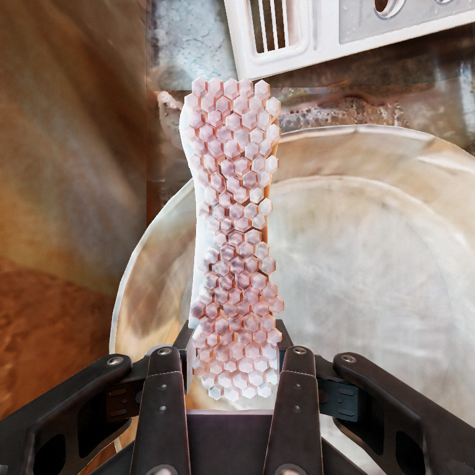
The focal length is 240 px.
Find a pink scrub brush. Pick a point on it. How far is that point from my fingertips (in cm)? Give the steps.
Where the fingertips would meet: at (234, 333), depth: about 14.8 cm
Pink scrub brush: at (234, 255), depth: about 11.5 cm
Ahead = object depth - fingertip depth = 11.5 - 14.8 = -3.3 cm
Right of the fingertips: about 0.1 cm
Down from the fingertips: about -5.1 cm
Distance = sqrt(ahead^2 + right^2 + down^2) = sqrt((-3.3)^2 + 0.1^2 + (-5.1)^2) = 6.1 cm
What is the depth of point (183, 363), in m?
0.108
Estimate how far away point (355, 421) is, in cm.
8.9
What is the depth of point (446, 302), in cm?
25.8
